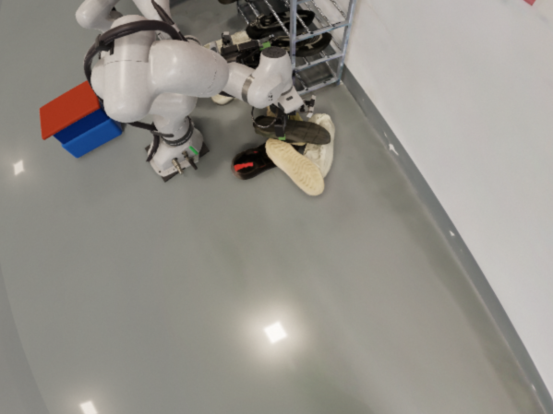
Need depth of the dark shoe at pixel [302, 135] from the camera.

Approx. 115.5 cm.

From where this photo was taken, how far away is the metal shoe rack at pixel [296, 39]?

Approx. 95.5 cm.

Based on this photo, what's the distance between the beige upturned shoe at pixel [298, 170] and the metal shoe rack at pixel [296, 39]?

Approx. 43.3 cm.

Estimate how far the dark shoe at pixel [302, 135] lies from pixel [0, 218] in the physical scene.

Approx. 137.3 cm.

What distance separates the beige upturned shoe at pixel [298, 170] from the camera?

Approx. 117.0 cm.

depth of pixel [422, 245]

Approx. 113.2 cm.

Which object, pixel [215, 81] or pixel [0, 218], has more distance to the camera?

Pixel [0, 218].

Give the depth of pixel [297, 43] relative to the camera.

Approx. 109.5 cm.

